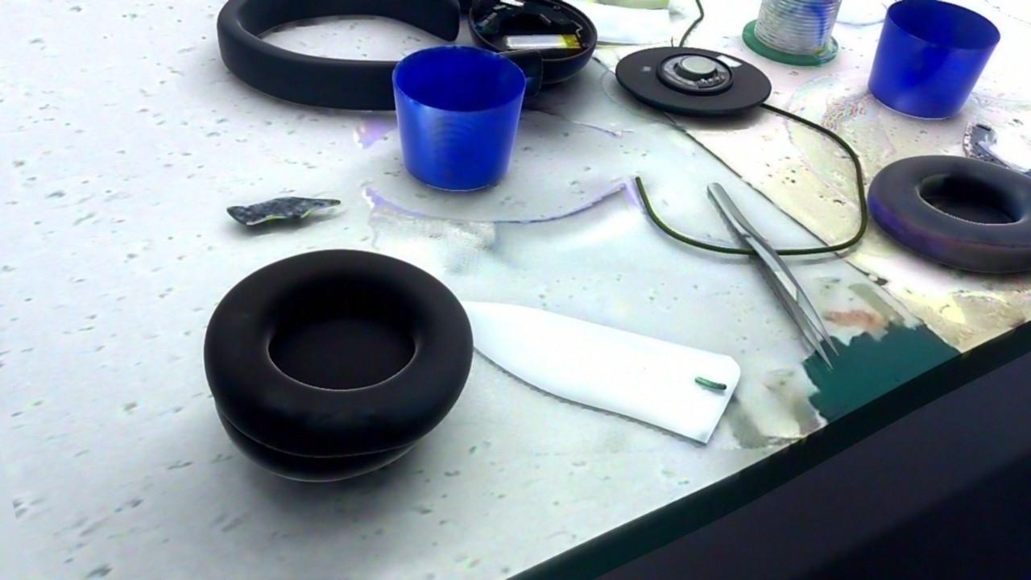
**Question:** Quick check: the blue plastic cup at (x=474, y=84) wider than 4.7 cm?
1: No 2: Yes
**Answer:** 2: Yes

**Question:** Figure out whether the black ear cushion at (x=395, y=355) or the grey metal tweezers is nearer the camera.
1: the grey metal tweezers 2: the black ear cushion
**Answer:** 2: the black ear cushion

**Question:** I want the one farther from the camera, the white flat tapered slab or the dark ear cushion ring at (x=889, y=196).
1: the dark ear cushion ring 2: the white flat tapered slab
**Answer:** 1: the dark ear cushion ring

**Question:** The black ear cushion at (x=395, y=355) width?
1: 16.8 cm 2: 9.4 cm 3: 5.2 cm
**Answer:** 2: 9.4 cm

